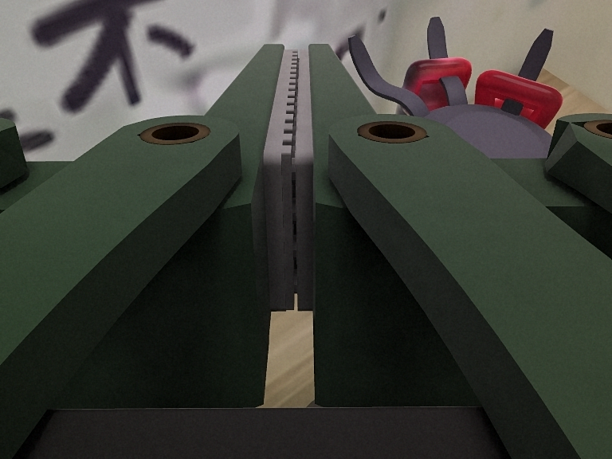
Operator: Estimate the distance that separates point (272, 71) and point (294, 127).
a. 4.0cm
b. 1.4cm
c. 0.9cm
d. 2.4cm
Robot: d
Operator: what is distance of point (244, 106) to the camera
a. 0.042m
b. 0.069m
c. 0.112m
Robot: b
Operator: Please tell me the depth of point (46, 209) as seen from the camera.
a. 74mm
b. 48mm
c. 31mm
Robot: c
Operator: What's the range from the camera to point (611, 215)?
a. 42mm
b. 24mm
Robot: a
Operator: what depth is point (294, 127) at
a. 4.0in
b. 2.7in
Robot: b
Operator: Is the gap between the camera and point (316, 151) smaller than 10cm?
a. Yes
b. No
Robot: a
